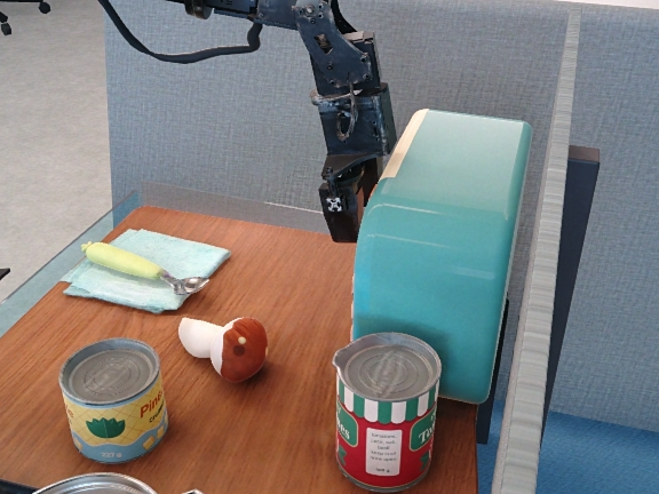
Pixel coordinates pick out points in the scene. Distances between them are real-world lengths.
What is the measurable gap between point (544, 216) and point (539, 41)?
1.534 ft

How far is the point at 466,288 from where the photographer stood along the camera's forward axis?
0.502 metres

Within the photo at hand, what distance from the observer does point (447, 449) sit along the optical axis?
54.1cm

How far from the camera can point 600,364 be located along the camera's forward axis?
2.692ft

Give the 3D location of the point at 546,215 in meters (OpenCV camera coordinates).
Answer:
(0.090, -0.013, 0.319)

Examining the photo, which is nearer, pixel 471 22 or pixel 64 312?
pixel 64 312

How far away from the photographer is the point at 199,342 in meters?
0.607

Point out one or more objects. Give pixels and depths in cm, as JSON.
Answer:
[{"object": "tomato can", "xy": [372, 436], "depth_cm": 48.3}, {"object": "spoon", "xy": [117, 256], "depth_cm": 71.0}, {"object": "light teal cloth", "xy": [102, 279], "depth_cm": 70.4}]

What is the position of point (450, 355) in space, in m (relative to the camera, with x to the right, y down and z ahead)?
(0.084, 0.075, 0.535)

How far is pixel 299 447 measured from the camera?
54.3 cm

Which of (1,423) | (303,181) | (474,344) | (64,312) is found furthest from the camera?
(303,181)

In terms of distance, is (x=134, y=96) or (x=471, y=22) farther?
(x=134, y=96)

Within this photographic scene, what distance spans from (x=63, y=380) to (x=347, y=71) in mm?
282

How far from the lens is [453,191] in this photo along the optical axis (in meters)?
0.533

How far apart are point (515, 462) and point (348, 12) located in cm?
64.1

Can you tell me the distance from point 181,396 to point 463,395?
8.30 inches

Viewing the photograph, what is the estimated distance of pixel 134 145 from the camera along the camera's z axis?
898mm

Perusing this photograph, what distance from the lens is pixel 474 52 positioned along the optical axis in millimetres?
754
